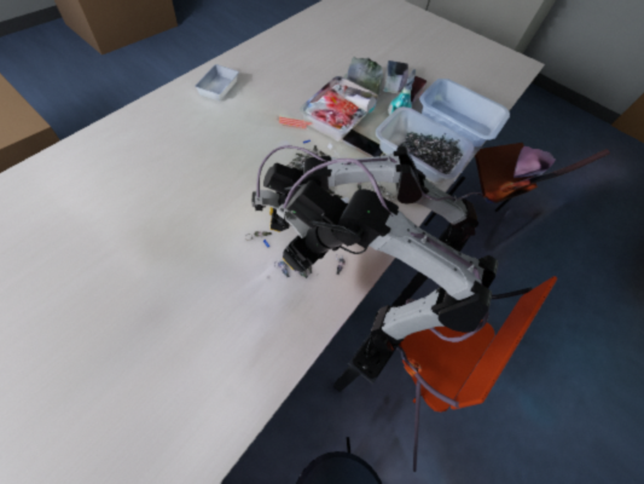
Along the camera's viewing axis, the white plastic tub @ [396, 120] is 1.38 meters out.
In this image, point [580, 416] is behind point [302, 108] by roughly 0.32 meters.
The distance between the lens and the grey green plastic bag @ [372, 76] is 1.46 meters.
Along the camera's viewing axis, the black phone @ [364, 147] is 1.36 meters out.
The depth of point [169, 205] is 1.13 meters.
The z-distance from the camera to point [29, 245] is 1.00 meters.
The camera is separated from point [367, 21] by 1.89 meters.
From the viewpoint of this photo, point [306, 368] is 0.92 meters away.
